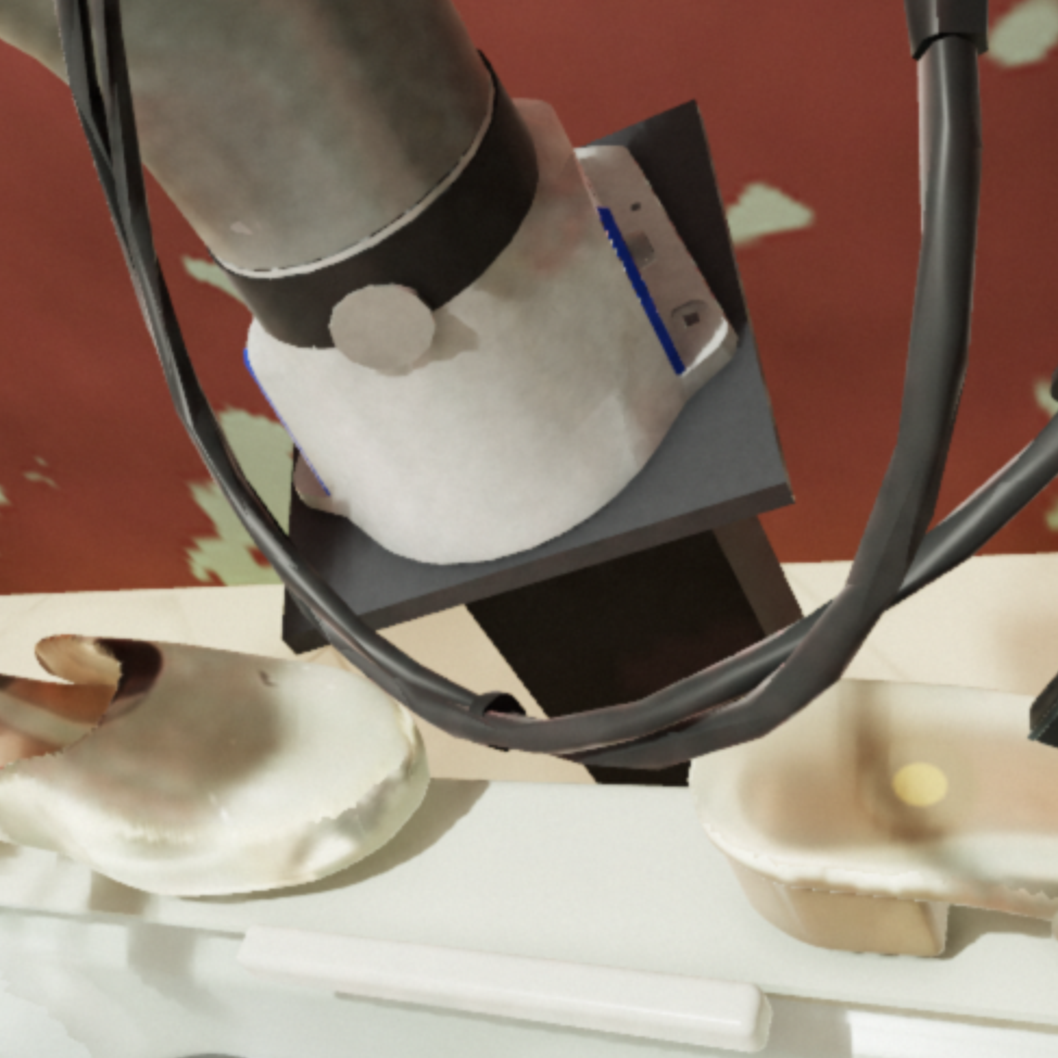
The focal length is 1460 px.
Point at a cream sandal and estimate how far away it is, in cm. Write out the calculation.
Pixel: (101, 750)
Edge pixels: (105, 875), (141, 639)
Size in pixels = sqrt((141 - 105)^2 + (875 - 639)^2) = 239 px
Physical size ≈ 8.8 cm
Depth = focal length * physical size / size in pixels = 1460 * 8.8 / 239 = 53.8 cm
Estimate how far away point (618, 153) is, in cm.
64.0
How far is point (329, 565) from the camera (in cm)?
58.3
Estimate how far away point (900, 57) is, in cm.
109.1
